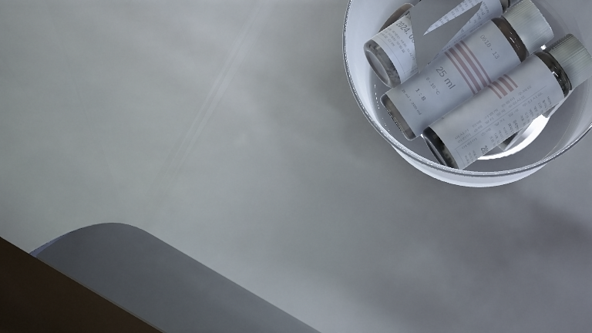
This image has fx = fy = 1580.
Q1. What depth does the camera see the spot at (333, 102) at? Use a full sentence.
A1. The distance from the camera to the spot at (333, 102) is 728 mm.

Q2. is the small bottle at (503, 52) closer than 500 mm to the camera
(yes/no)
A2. no

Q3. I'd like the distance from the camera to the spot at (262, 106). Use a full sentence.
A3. Measured from the camera, the spot at (262, 106) is 730 mm away.

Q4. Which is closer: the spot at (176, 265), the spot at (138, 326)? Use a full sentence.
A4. Comparing the spot at (176, 265) with the spot at (138, 326), the nearer to the camera is the spot at (176, 265).

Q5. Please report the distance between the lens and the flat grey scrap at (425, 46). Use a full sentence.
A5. The estimated depth of the flat grey scrap at (425, 46) from the camera is 678 mm.

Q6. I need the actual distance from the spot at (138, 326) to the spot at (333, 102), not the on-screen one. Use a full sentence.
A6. The direct distance between the spot at (138, 326) and the spot at (333, 102) works out to 748 mm.

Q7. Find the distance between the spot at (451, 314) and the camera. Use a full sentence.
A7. The spot at (451, 314) is at a depth of 707 mm.

